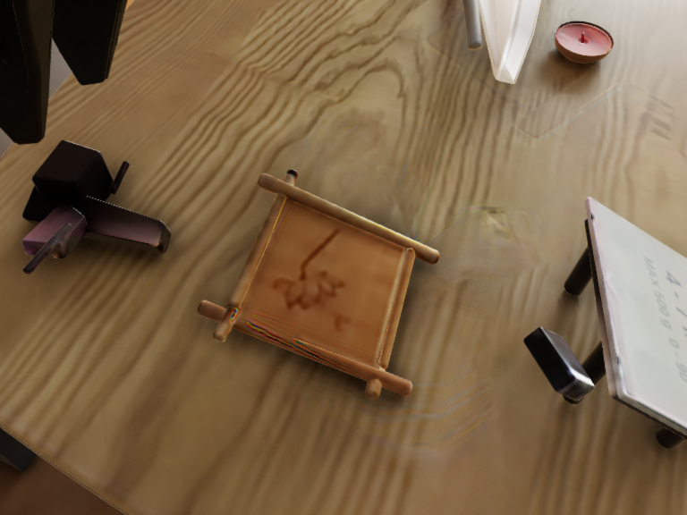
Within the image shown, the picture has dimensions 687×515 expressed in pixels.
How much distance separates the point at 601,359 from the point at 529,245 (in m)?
0.089

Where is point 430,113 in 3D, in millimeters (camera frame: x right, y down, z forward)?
(49, -80, 354)

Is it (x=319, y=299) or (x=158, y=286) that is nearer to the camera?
(x=319, y=299)

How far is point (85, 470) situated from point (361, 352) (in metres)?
0.112

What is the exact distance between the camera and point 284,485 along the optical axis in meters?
0.233

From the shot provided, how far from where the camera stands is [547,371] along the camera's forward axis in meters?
0.197

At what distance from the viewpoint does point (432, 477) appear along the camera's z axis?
0.775 ft

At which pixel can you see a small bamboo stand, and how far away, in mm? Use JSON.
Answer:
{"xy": [335, 281], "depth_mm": 265}

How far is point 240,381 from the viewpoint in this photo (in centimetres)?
25.7

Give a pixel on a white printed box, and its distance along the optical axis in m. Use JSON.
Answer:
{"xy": [653, 334], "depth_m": 0.219}

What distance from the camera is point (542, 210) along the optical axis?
1.032ft

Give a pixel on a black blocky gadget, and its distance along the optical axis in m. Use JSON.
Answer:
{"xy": [85, 188], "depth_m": 0.289}

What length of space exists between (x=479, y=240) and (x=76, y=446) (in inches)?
7.64

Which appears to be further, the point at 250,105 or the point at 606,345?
the point at 250,105

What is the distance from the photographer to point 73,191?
28.5 centimetres

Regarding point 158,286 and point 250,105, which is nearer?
point 158,286

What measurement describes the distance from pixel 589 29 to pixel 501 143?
0.376ft

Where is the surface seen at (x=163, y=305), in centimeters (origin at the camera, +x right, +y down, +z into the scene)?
(-7.9, 2.1, 27.6)

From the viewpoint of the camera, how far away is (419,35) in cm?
39.6

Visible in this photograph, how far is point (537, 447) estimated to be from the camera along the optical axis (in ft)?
0.801
